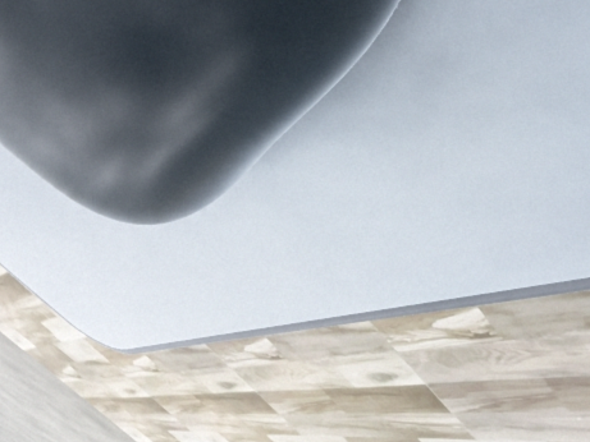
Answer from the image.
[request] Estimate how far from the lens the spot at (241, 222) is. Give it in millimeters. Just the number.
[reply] 165
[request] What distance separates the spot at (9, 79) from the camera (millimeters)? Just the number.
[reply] 101
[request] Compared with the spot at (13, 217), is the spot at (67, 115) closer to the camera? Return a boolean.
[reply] True
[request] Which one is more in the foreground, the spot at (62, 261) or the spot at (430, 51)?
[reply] spot at (430, 51)
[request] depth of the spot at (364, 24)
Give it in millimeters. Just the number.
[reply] 89
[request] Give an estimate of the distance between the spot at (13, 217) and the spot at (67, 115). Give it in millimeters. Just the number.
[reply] 140
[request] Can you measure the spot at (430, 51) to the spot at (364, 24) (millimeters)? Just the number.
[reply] 22
